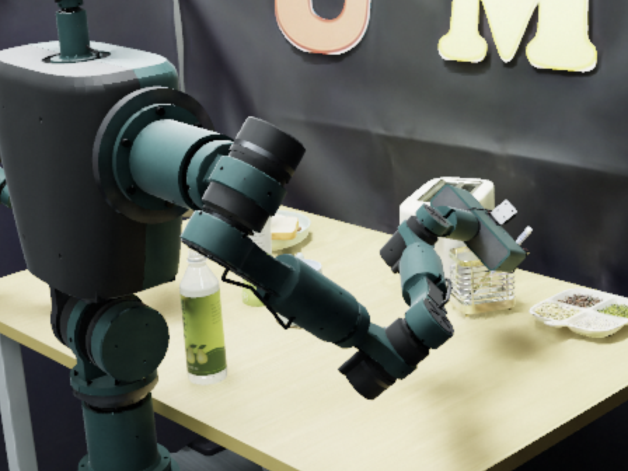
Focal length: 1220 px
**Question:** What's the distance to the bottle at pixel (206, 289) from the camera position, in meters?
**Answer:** 1.85 m

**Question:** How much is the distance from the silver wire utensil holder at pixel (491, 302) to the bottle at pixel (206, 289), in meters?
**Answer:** 0.52 m

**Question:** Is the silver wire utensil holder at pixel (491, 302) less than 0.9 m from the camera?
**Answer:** no

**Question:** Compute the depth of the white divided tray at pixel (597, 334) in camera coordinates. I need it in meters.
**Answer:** 1.96 m

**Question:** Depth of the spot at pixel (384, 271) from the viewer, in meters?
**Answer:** 2.33 m

